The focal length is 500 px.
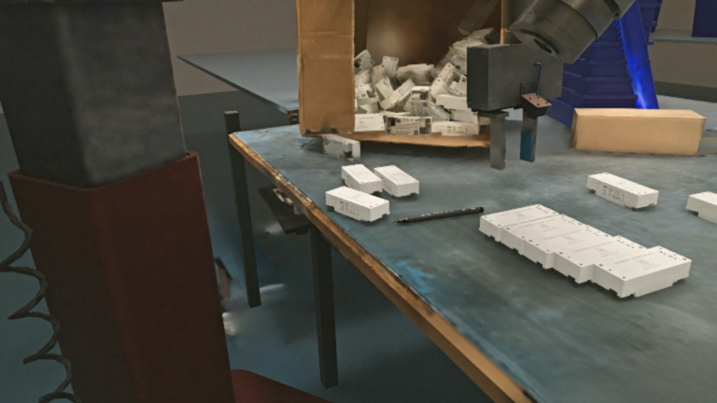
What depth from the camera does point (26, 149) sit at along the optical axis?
47.3 centimetres

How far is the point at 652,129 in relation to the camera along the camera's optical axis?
0.932 meters

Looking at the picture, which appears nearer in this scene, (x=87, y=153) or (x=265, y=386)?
(x=87, y=153)

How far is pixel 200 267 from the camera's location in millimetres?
567

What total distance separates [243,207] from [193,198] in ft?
3.738

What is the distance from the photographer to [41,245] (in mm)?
504

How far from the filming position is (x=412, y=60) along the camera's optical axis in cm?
129.5

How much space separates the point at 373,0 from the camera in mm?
1273

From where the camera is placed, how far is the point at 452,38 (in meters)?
1.247

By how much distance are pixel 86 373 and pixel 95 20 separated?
1.244 ft

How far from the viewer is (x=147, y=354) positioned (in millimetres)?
517

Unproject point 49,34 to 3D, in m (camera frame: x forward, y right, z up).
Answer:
(0.401, -0.250, 0.136)

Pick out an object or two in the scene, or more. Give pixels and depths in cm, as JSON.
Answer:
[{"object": "small cardboard box", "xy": [638, 122], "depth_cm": 93.5}, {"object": "white component", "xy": [366, 203], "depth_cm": 68.2}, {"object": "marked component", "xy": [641, 269], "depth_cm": 49.6}, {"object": "heaped white driver", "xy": [454, 80], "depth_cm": 103.5}]

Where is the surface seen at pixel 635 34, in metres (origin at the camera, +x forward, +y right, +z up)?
(0.964, 0.539, 0.326)

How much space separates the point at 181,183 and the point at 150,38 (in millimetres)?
146

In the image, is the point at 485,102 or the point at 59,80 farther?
the point at 485,102

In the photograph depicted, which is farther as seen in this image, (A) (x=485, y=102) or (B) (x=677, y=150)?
(B) (x=677, y=150)

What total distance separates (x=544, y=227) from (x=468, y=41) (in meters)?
0.584
